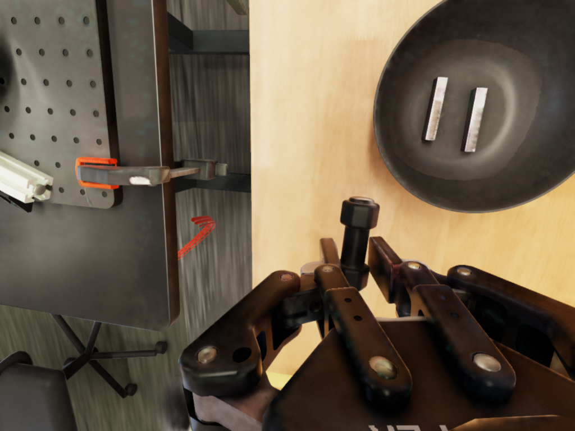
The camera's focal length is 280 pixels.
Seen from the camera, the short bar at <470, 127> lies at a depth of 0.266 m.
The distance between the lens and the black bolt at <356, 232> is 0.155 m.
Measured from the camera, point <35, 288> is 0.350 m away.
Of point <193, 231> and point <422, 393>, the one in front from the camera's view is point <422, 393>.
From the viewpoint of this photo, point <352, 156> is 0.307 m away.
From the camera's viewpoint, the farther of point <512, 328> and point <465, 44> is point <465, 44>.
